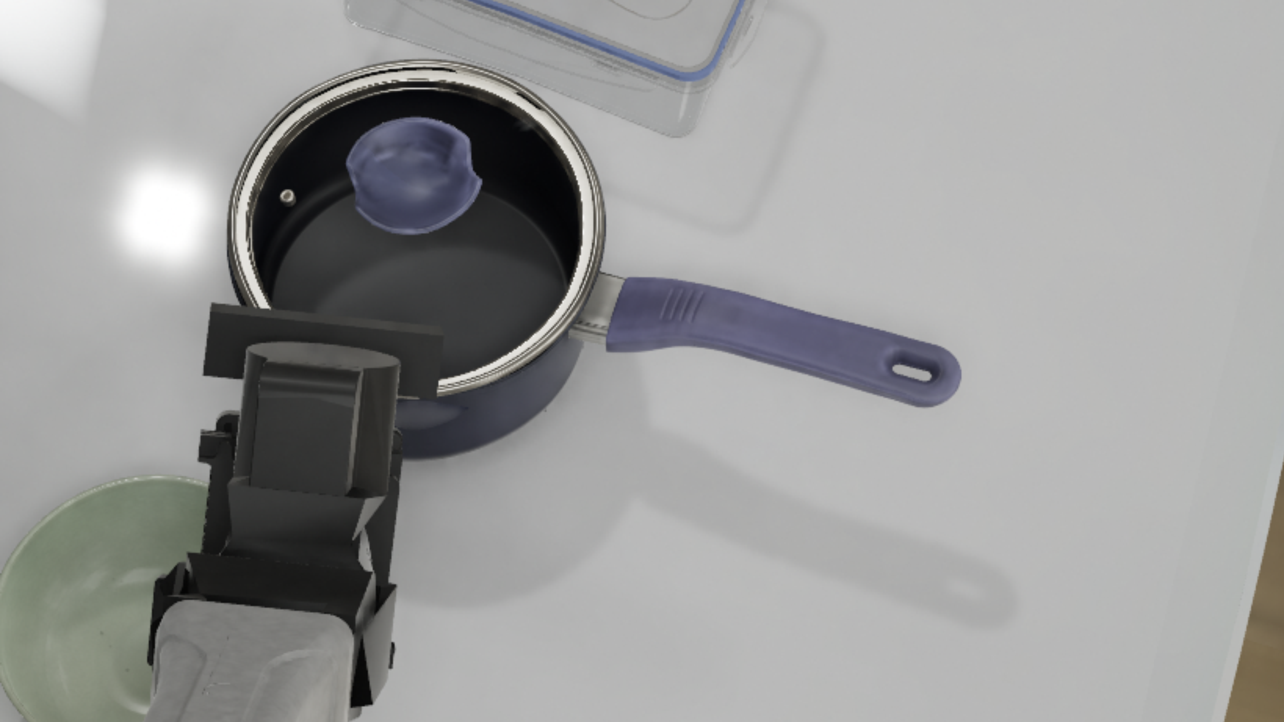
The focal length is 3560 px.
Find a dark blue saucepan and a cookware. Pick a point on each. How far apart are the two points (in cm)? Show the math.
Dark blue saucepan: pixel (476, 412), depth ≈ 157.3 cm
Cookware: pixel (470, 204), depth ≈ 152.4 cm
Offset in the image plane ≈ 9.4 cm
Depth offset = 157.3 - 152.4 = 4.9 cm
Straight-line distance = sqrt(offset in the image plane^2 + depth offset^2) = sqrt(9.4^2 + 4.9^2) = 10.6 cm
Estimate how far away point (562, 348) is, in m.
1.58
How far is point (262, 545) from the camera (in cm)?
128.2
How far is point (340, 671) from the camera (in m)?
1.20
